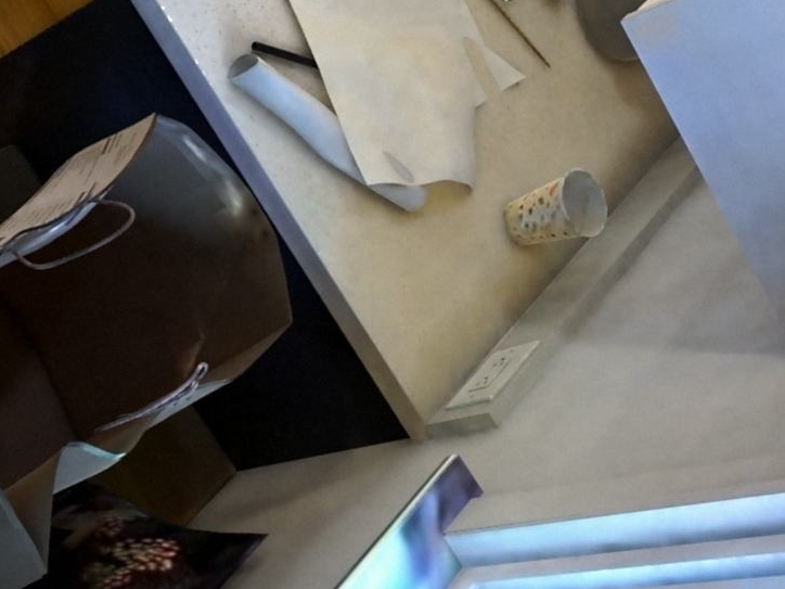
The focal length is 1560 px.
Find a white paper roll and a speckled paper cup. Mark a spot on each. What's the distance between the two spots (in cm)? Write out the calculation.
White paper roll: at (256, 75), depth ~ 172.0 cm
Speckled paper cup: at (561, 199), depth ~ 192.9 cm
Gap in the image plane ~ 37.8 cm
Depth gap = 192.9 - 172.0 = 20.9 cm
Total distance = sqrt(gap in the image plane**2 + depth gap**2) = sqrt(37.8**2 + 20.9**2) = 43.2 cm
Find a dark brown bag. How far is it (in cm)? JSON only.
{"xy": [76, 362], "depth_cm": 193.0}
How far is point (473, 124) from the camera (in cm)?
200.6
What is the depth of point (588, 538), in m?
1.475
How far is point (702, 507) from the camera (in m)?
1.369
